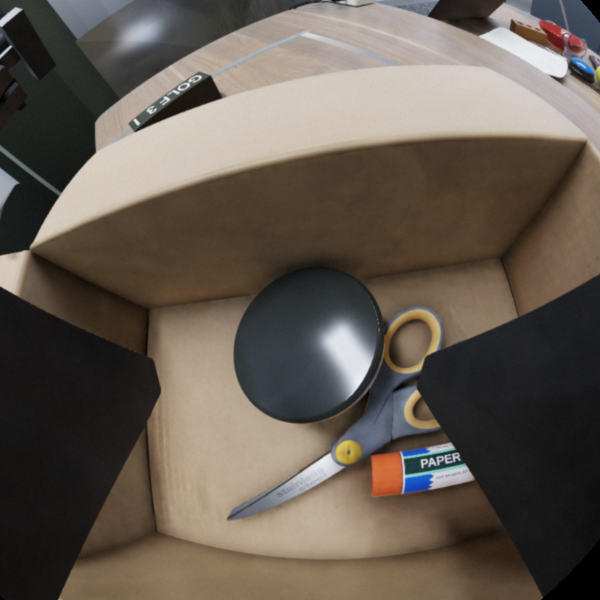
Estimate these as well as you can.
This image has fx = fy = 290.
(1) Find the distance between the surface at (195, 77) and the camera. (in centimetres) Reply in plain English.
Solution: 30.6 centimeters from the camera.
(2) Looking at this photo, what's the depth of the black laptop located at (436, 8)? (in centimetres) Reply in plain English.
Solution: Roughly 36.0 centimeters from the viewpoint.
(3) Range to the scissors located at (390, 420)? (in centimetres) Reply in plain English.
Solution: Estimated at 15.7 centimeters.
(4) Estimate the camera's range to the surface at (434, 185). (in centimetres) Reply in plain English.
Solution: The surface at (434, 185) sits about 10.8 centimeters away.
(5) The surface at (33, 295) and the scissors located at (390, 420): distance? (in centimetres) Reply in plain English.
Solution: Approximately 22.6 centimeters.
(6) Estimate the distance that separates the surface at (434, 185) and the black laptop located at (436, 8). (in centimetres) Reply in plain English.
Solution: About 71.7 centimeters apart.
